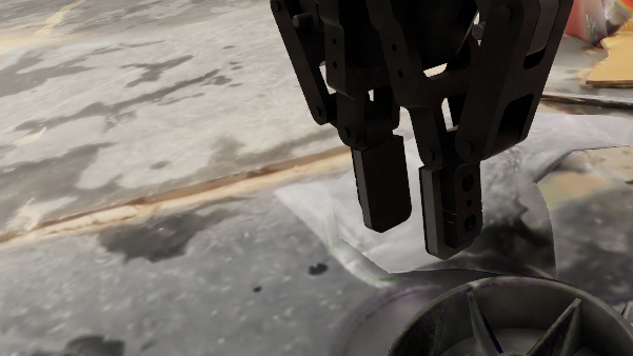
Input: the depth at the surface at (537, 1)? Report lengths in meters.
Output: 0.173
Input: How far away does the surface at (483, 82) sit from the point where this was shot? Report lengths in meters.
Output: 0.190
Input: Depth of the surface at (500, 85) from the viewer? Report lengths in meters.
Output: 0.185
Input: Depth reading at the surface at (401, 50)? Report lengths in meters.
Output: 0.208
